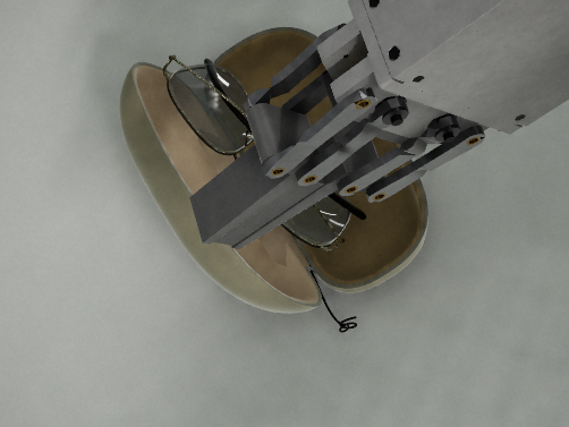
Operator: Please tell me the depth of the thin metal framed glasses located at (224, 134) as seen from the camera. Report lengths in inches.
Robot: 29.1 inches.
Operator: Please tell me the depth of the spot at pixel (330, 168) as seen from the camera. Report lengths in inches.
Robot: 20.3 inches.
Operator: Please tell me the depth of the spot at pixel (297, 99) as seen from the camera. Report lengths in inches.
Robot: 20.6 inches.
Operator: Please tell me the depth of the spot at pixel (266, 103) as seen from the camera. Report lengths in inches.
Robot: 20.3 inches.
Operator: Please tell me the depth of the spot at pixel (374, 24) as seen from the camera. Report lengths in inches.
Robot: 18.5 inches.
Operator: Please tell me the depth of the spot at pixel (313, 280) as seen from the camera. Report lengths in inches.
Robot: 27.9 inches.
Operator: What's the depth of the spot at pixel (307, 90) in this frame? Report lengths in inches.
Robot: 20.5 inches.
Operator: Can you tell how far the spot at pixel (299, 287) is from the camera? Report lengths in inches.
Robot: 27.8 inches.
